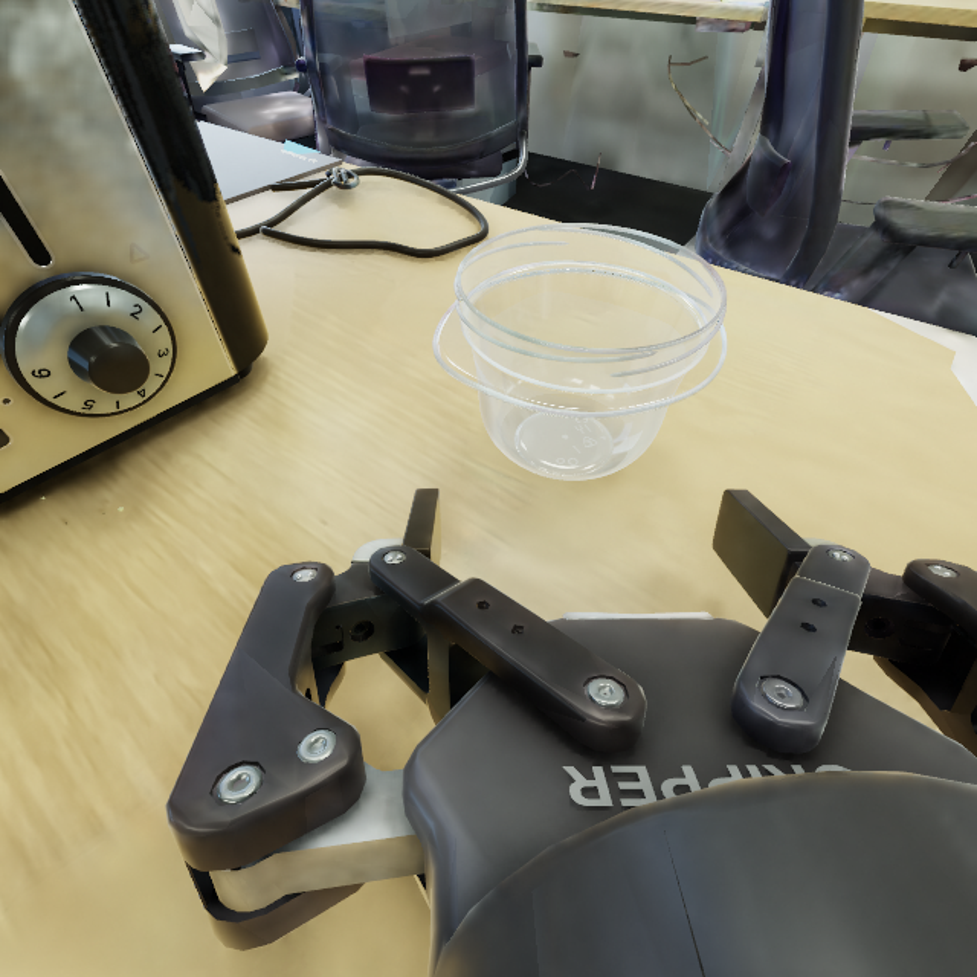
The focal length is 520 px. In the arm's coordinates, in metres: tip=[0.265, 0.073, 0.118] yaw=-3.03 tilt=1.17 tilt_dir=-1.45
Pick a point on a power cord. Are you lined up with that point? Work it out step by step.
Power cord: at (328, 183)
Spot straight below the gripper: (564, 536)
Offset right in the picture ≈ -0.150 m
Offset up in the picture ≈ 0.335 m
Picture right, in the arm's axes = (cos(yaw), sin(yaw)) = (cos(-3.03), sin(-3.03)) = (-0.994, -0.111)
Picture up, in the arm's axes = (-sin(yaw), cos(yaw)) = (0.111, -0.994)
Move = offset right × picture right + offset up × picture up = -0.150 × (-0.994, -0.111) + 0.335 × (0.111, -0.994) = (0.186, -0.316) m
Goal = tip + move = (0.265, 0.073) + (0.186, -0.316) = (0.451, -0.243) m
Distance to move = √(0.186² + (-0.316)²) = 0.367 m
Lined up (within 0.02 m)? 0.367 ≥ 0.02, so no
